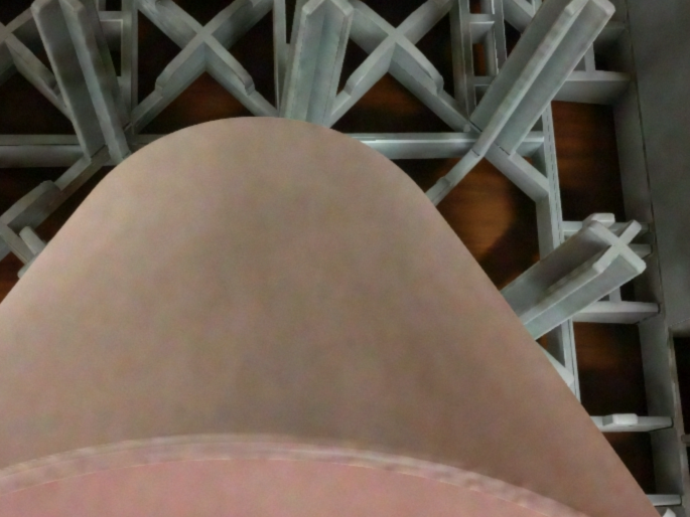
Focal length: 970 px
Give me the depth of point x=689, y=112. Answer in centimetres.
Roughly 25.2cm
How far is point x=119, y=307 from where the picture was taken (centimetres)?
Roughly 7.0cm
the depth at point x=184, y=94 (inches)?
Roughly 11.3in
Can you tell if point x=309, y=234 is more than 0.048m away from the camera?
Yep
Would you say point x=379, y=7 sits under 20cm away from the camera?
Nope
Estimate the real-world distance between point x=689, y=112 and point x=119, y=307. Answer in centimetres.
Roughly 21.4cm
